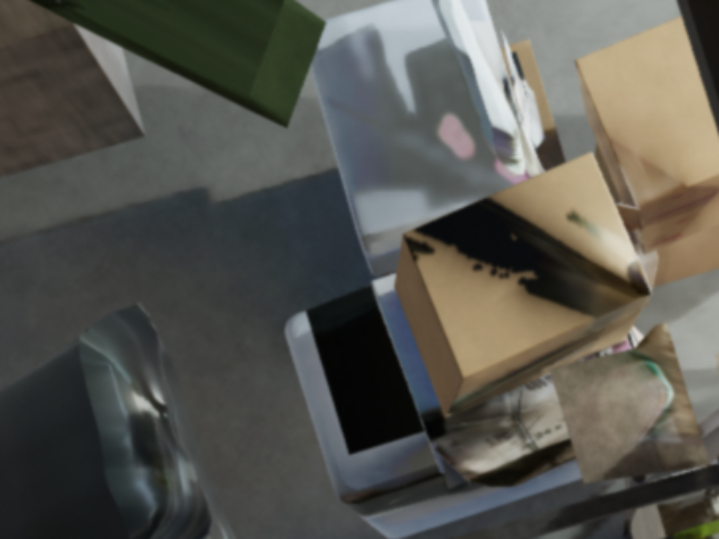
Question: How much distance lies between the cardboard box near 508,264 and the cardboard sheet near 641,411, point to point?
A: 11 centimeters
B: 6 centimeters
C: 37 centimeters
D: 20 centimeters
Answer: C

Question: Please report the distance between the lens and the cardboard sheet near 641,411.
A: 946 centimeters
B: 201 centimeters
C: 93 centimeters
D: 436 centimeters
Answer: D

Question: distance from pixel 678,193 to pixel 345,323?
A: 137 centimeters
B: 476 centimeters
C: 73 centimeters
D: 255 centimeters
Answer: C

Question: If I'm looking through this camera, how far away is the cardboard box near 508,264?
A: 302 centimeters
B: 212 centimeters
C: 431 centimeters
Answer: C

Question: What's the range from the camera to pixel 489,377?
A: 798 centimeters
B: 437 centimeters
C: 239 centimeters
Answer: B

